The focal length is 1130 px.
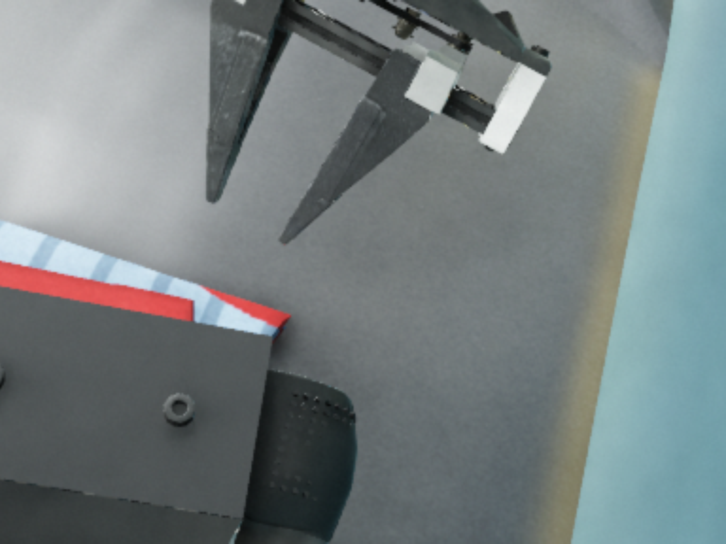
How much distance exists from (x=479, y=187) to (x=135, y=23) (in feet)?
0.657

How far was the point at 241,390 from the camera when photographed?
0.184 meters

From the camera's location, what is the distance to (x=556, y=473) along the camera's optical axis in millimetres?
482

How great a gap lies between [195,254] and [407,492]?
145mm

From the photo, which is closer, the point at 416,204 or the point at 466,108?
the point at 466,108

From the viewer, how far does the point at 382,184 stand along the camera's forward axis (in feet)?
1.840

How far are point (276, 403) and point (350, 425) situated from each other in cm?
1.4

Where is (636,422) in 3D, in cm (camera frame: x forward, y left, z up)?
(46.4, -11.2, -6.2)

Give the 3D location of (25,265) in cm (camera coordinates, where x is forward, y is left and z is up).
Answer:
(48.1, 14.4, 0.3)

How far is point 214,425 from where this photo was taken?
0.591 feet

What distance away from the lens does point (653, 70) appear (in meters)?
0.654

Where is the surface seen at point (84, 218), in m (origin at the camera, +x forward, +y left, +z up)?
(0.512, 0.126, 0.024)

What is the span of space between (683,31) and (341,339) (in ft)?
0.949

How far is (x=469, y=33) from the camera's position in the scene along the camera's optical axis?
399 mm

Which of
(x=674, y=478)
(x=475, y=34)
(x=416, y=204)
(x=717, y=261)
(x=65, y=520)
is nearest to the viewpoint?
(x=65, y=520)

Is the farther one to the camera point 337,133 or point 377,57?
point 337,133

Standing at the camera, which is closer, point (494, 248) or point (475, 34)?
point (475, 34)

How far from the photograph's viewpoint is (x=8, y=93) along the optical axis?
0.548 meters

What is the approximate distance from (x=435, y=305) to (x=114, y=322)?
1.132 feet

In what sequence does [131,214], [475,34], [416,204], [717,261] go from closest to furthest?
[475,34] < [717,261] < [131,214] < [416,204]

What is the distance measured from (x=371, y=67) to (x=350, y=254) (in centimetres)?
13.6

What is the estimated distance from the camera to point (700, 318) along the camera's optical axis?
47.2cm

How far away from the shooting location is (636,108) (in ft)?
2.073
